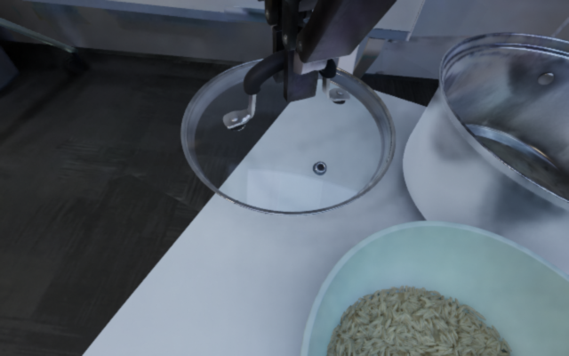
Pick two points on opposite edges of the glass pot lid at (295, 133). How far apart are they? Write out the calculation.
Real size: about 16.2 cm
Edges: (192, 169), (384, 103)
Size in the image = sqrt((384 - 192)^2 + (169 - 103)^2) = 203 px
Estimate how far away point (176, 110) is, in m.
1.215
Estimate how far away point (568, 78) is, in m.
0.228
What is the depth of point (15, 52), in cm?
143.0
